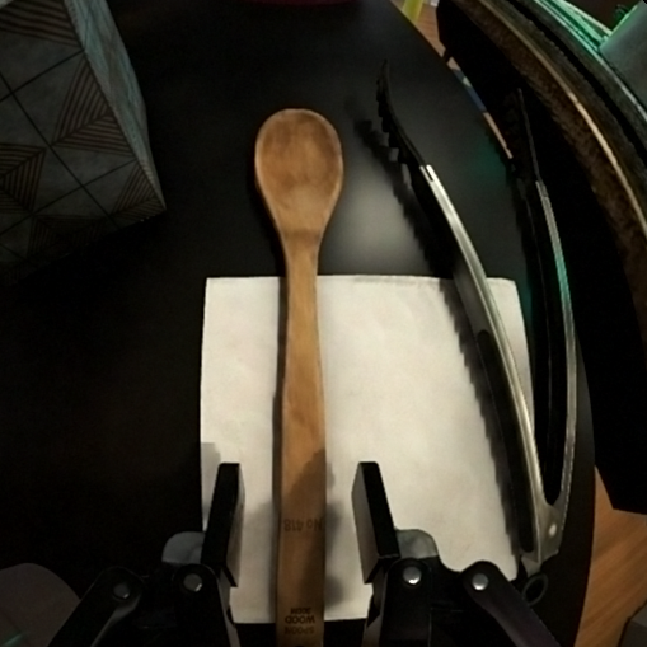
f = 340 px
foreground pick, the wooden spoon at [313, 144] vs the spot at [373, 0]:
the wooden spoon at [313, 144]
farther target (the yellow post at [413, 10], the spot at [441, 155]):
the yellow post at [413, 10]
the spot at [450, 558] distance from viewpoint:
0.128 m
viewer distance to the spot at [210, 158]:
0.171 m
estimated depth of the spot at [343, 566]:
0.123 m
